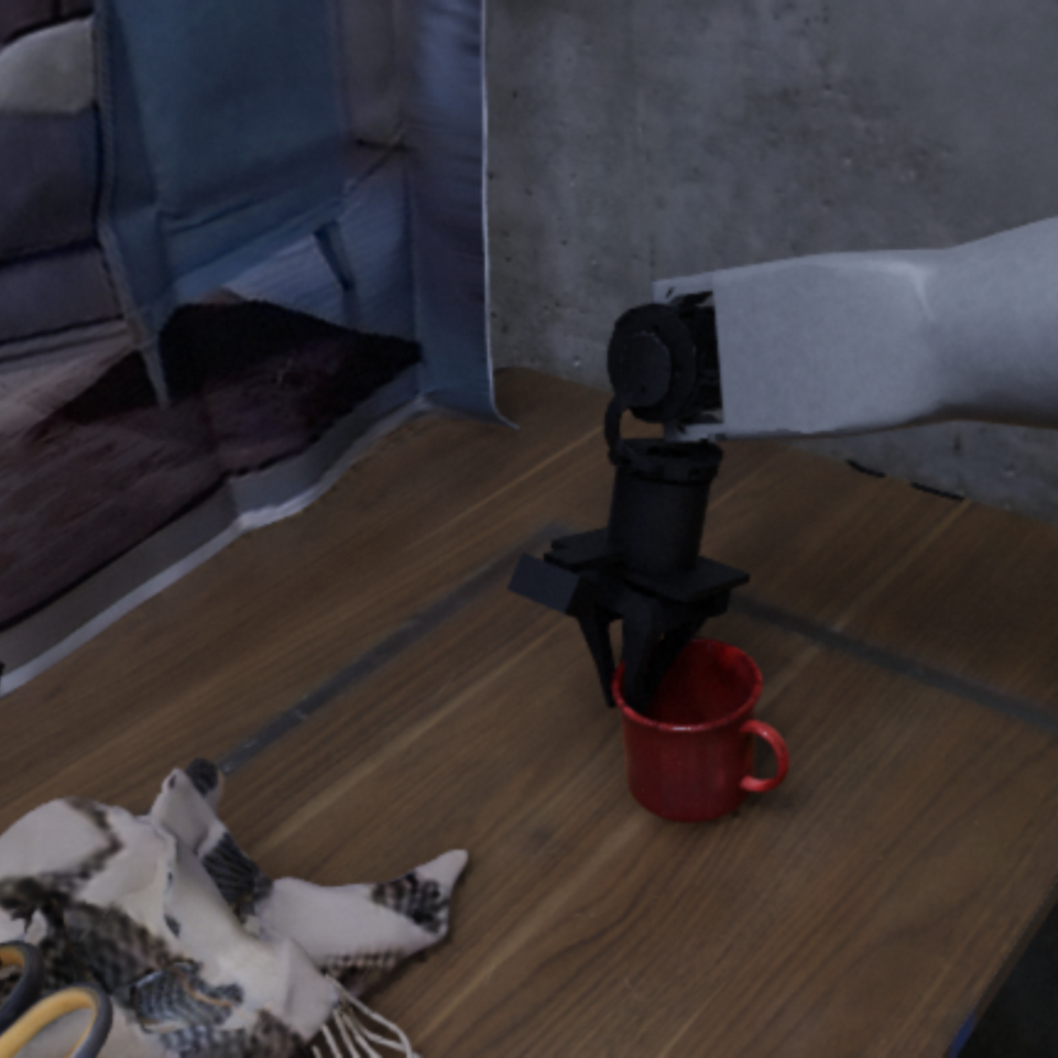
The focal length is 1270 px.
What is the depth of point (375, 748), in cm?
85.7
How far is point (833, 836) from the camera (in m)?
0.757
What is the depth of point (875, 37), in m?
0.939
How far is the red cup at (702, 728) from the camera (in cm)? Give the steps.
Actual size ≈ 8.3 cm
Edges: (624, 753), (756, 712)
Size in the image = √((756 − 624)² + (753 − 712)²) = 138 px
Depth = focal length × actual size / size in the image = 1270 × 8.3 / 138 = 76.4 cm
